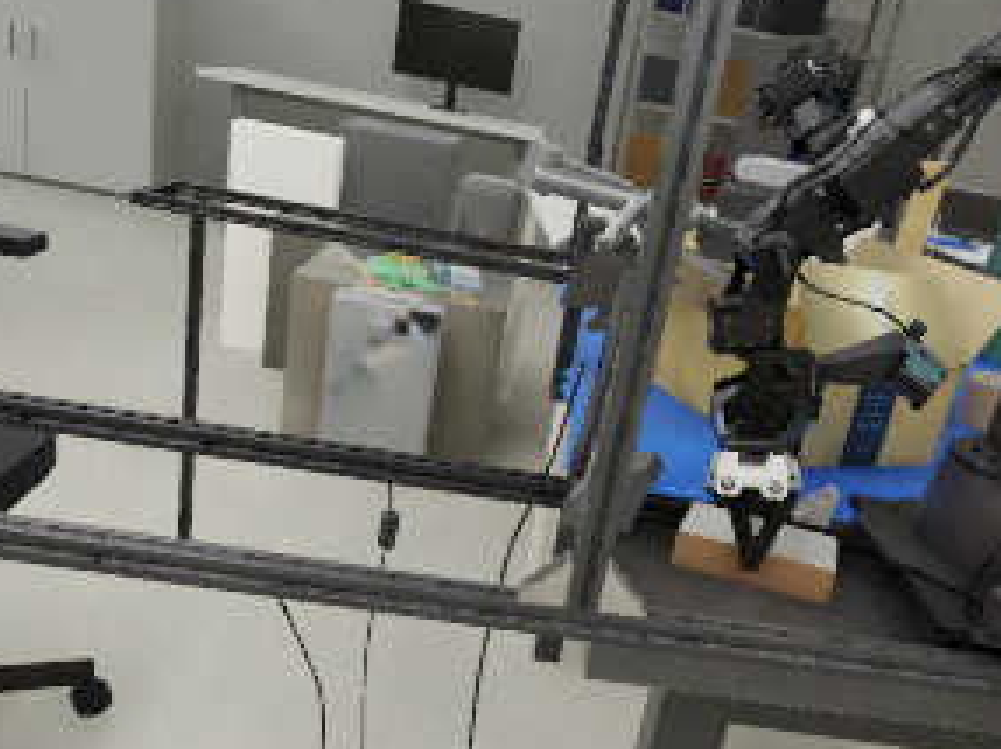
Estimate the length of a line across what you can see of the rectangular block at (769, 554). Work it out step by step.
Physical size ≈ 11.2 cm
Endpoints: (679, 531), (836, 572)
Size in pixels = √((836 − 679)² + (572 − 531)²) = 162 px
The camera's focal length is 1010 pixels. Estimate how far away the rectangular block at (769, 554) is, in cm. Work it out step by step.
Distance = focal length × physical size / size in pixels = 1010 × 11.2 / 162 = 69.8 cm
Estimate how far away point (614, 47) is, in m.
1.614
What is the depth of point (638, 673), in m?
0.624
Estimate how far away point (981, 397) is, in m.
1.223
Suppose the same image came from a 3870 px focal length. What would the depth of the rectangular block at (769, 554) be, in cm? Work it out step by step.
Distance = focal length × physical size / size in pixels = 3870 × 11.2 / 162 = 267.6 cm
